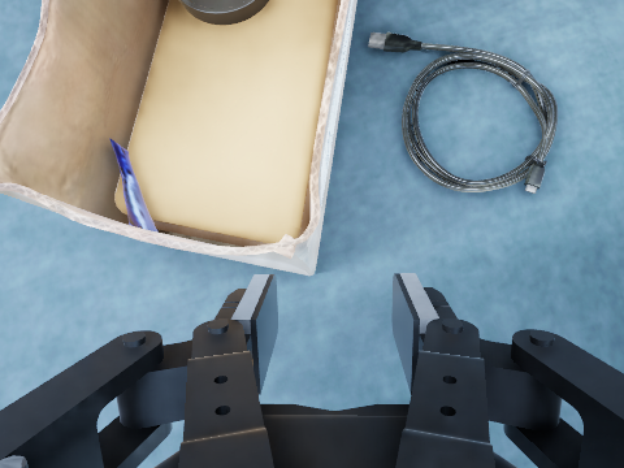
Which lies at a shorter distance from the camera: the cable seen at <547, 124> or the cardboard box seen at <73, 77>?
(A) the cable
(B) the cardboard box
B
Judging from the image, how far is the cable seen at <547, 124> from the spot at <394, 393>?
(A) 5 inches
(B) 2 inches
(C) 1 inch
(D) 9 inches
D
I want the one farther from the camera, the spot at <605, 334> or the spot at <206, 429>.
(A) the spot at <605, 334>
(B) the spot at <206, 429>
A
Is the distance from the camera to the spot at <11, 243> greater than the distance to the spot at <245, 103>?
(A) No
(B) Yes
B
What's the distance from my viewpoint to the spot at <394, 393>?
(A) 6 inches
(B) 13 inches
B
